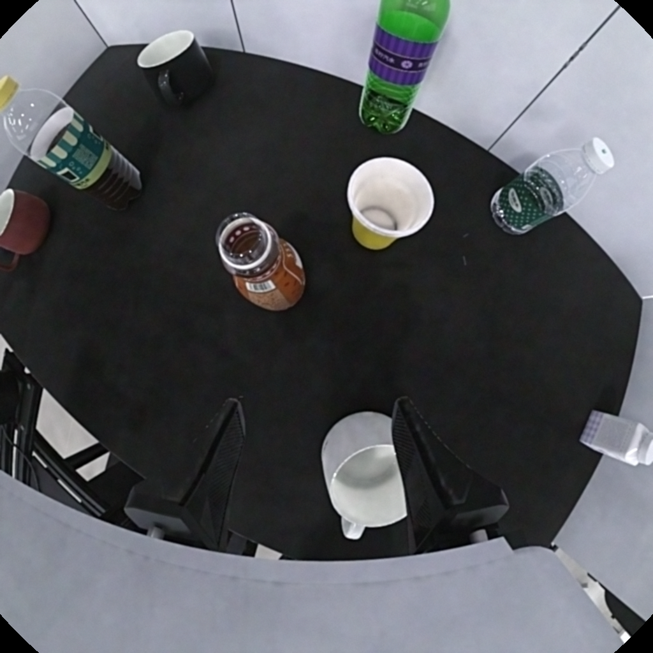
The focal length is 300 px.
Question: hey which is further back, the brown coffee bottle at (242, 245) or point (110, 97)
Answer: It's point (110, 97).

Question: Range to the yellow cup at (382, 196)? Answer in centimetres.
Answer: It's 28.8 centimetres away.

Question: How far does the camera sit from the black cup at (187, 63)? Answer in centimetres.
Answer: That's 24.9 centimetres.

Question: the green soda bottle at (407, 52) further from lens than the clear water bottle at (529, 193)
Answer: nope

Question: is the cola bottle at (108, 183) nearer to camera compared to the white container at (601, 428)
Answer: yep

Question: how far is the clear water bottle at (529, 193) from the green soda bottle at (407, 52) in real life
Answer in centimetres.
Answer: Approximately 18.2 centimetres.

